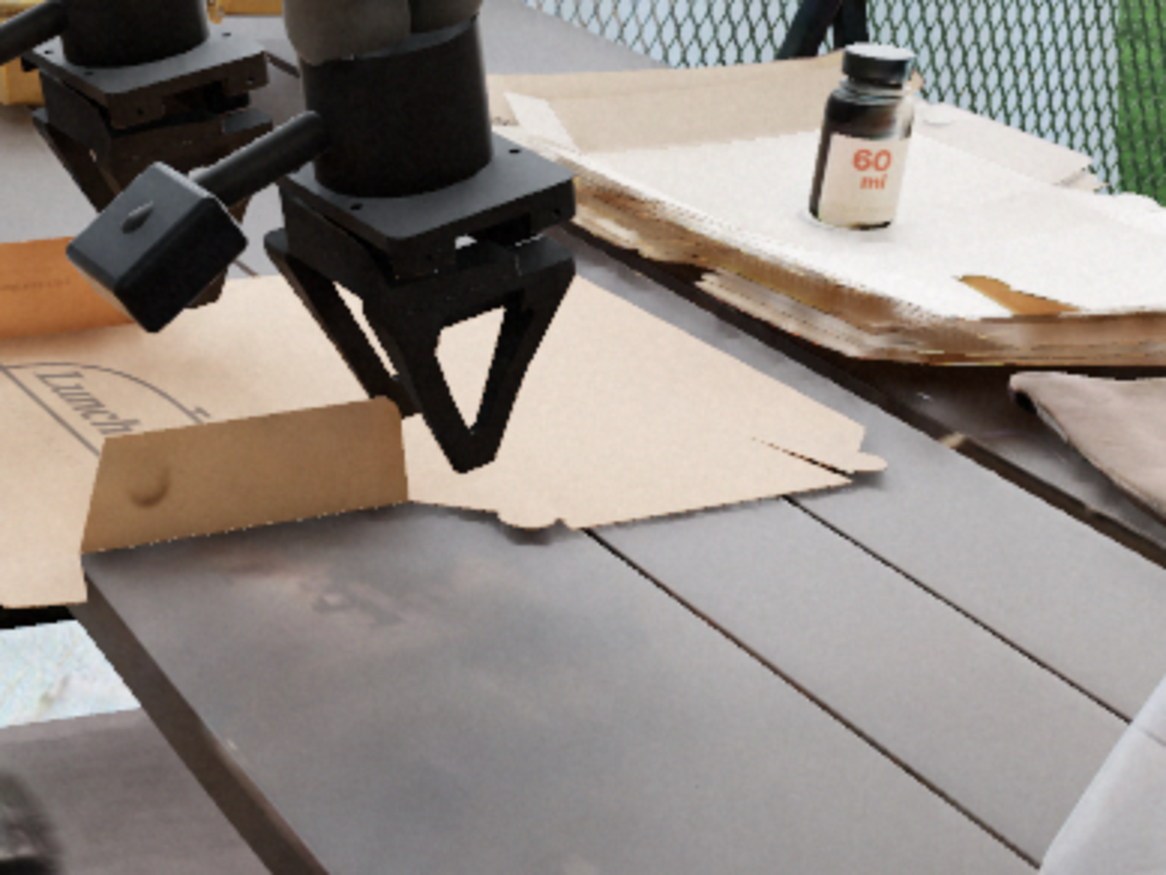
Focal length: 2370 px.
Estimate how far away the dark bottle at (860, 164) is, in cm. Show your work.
Real size ≈ 6.8 cm
Opposite edges: (849, 230), (874, 81)
Size in pixels = √((874 − 849)² + (230 − 81)²) = 151 px
Distance from the camera = focal length × real size / size in pixels = 2370 × 6.8 / 151 = 106.7 cm
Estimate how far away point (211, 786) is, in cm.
65.4
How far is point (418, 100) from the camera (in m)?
0.704
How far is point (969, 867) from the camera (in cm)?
60.8
